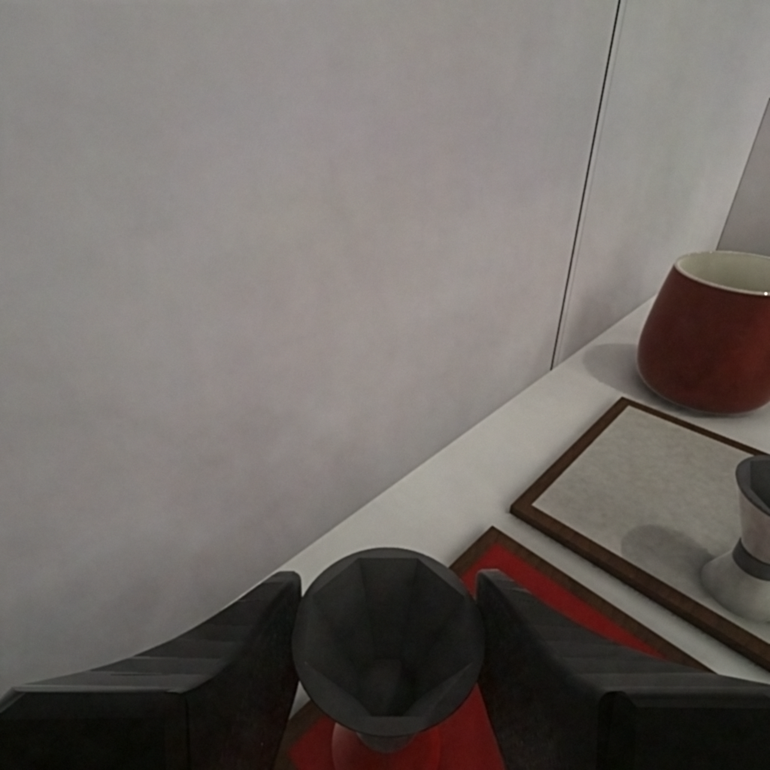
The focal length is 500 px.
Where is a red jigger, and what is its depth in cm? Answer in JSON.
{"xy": [406, 648], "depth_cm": 12.8}
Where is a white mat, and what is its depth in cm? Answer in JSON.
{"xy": [599, 495], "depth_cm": 26.8}
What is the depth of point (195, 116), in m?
0.139
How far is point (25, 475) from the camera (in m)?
0.144
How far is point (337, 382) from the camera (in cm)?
22.1
